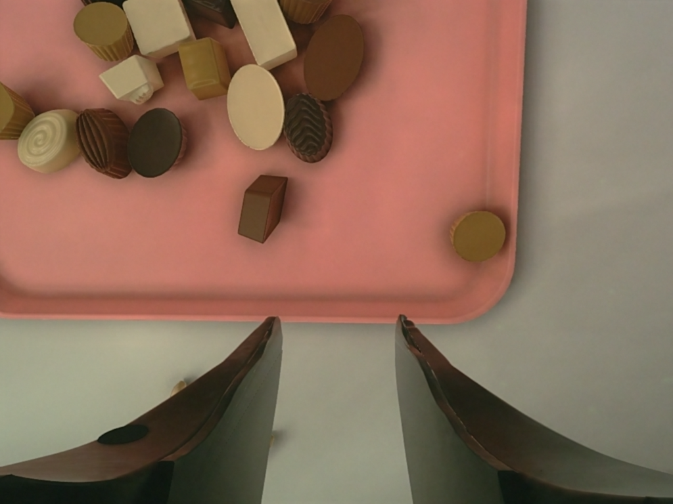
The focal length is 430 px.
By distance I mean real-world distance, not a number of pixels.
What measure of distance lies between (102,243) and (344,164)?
0.145 meters

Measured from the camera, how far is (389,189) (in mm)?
232

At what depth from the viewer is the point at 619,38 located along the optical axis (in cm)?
21.9

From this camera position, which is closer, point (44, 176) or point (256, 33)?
point (256, 33)

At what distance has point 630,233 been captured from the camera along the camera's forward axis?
23.2 centimetres

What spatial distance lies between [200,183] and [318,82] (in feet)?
0.276

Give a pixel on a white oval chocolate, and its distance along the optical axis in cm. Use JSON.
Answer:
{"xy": [261, 92], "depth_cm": 21.7}

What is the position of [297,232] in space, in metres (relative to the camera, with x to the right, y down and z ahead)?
(-0.022, -0.011, 0.238)

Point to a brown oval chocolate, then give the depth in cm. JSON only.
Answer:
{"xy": [341, 56], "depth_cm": 21.2}

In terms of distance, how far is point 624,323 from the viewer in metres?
0.239

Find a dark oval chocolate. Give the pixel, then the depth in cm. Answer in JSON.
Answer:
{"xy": [167, 132], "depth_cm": 21.9}

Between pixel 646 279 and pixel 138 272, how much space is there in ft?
0.929

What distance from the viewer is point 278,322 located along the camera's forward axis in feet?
0.459

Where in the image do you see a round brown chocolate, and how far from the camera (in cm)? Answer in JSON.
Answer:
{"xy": [483, 234], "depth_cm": 21.6}

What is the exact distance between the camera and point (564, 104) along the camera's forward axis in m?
0.225

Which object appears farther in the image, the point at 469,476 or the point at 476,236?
the point at 476,236

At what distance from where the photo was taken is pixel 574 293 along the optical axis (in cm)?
23.8

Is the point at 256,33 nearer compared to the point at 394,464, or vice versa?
the point at 256,33

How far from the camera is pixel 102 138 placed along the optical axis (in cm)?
22.1

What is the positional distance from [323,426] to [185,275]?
0.396 feet

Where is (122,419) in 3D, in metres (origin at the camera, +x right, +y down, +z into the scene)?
(-0.132, 0.104, 0.265)
